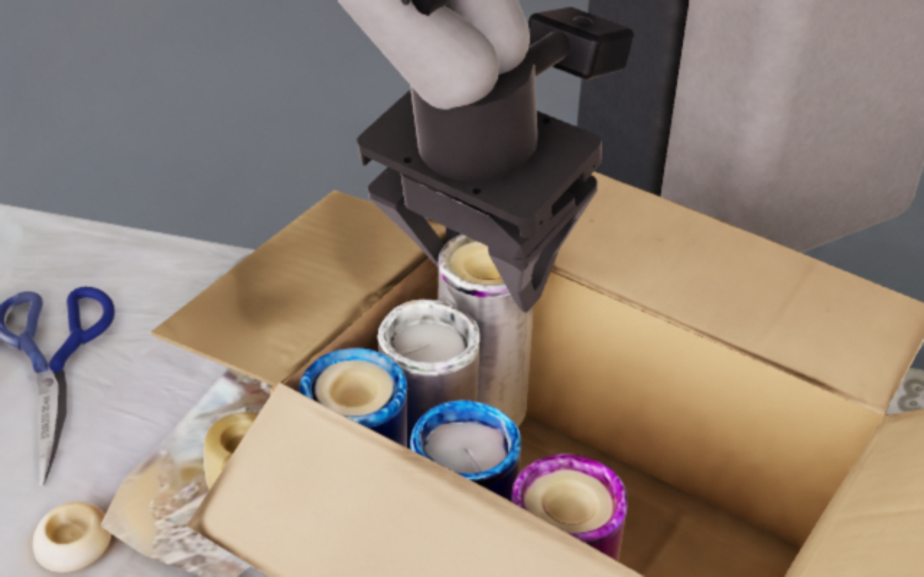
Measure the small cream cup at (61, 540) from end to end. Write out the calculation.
Physical size ≈ 3.8 cm
Opposite edges: (34, 554), (102, 520)
Size in the image = √((102 - 34)² + (554 - 520)²) = 76 px
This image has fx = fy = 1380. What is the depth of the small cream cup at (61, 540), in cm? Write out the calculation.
Depth = focal length × physical size / size in the image = 1380 × 3.8 / 76 = 69.0 cm
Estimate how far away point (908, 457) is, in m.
0.61
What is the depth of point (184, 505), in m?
0.75
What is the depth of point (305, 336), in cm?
68.5
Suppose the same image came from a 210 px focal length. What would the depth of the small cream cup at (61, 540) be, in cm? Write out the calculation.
Depth = focal length × physical size / size in the image = 210 × 3.8 / 76 = 10.5 cm
